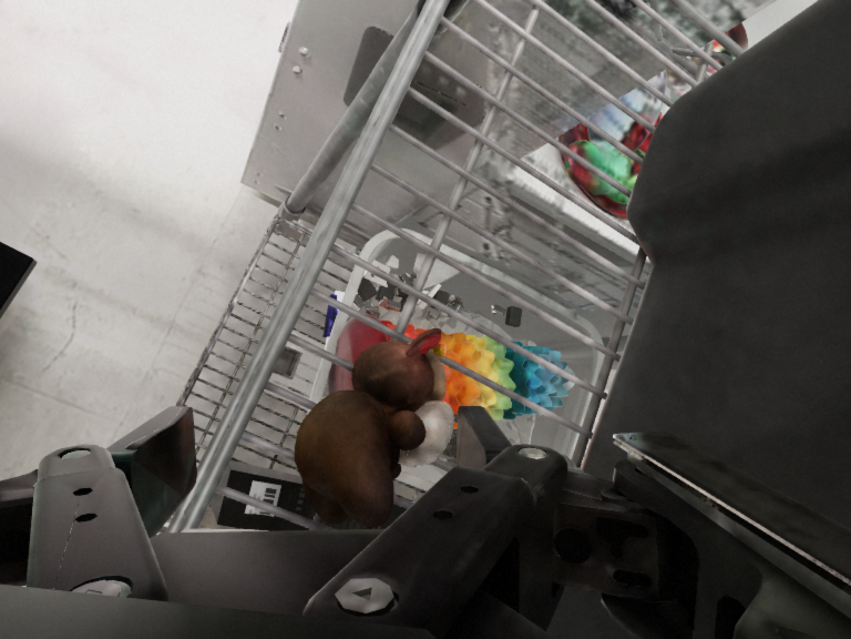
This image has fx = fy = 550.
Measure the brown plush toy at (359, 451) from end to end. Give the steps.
True size ~ 7.2 cm
Opposite edges: (313, 507), (444, 351)
Size in pixels = sqrt((444 - 313)**2 + (507 - 351)**2) = 204 px
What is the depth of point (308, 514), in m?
0.665
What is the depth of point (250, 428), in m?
0.908
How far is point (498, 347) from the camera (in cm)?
65.9
